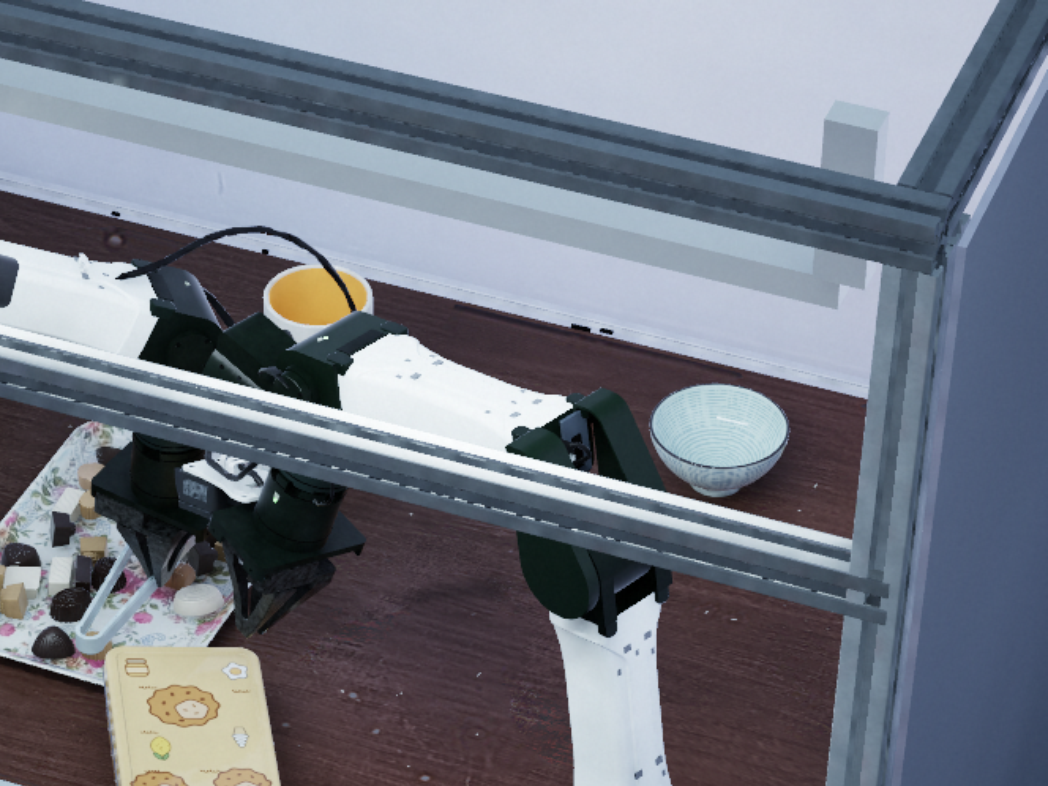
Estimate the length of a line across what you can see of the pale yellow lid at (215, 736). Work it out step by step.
Real span ≈ 12.3 cm
Edge pixels: (112, 749), (271, 729)
Span in the image = √((271 - 112)² + (749 - 729)²) = 160 px
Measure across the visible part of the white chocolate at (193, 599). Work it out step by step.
Real span ≈ 4.0 cm
Edge pixels: (173, 599), (223, 599)
Span in the image = 223 - 173 = 50 px
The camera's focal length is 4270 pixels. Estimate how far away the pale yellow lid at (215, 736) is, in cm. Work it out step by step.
Distance from the camera = focal length × real span / span in the image = 4270 × 12.3 / 160 = 328.3 cm
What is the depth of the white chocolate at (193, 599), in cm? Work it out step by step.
Distance from the camera = focal length × real span / span in the image = 4270 × 4.0 / 50 = 341.6 cm
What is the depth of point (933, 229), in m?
2.141
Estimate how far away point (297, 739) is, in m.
3.267
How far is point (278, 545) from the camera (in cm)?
303.9
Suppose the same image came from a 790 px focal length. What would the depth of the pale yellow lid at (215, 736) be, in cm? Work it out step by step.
Distance from the camera = focal length × real span / span in the image = 790 × 12.3 / 160 = 60.7 cm
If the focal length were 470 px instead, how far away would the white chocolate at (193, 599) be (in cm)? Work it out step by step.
Distance from the camera = focal length × real span / span in the image = 470 × 4.0 / 50 = 37.6 cm
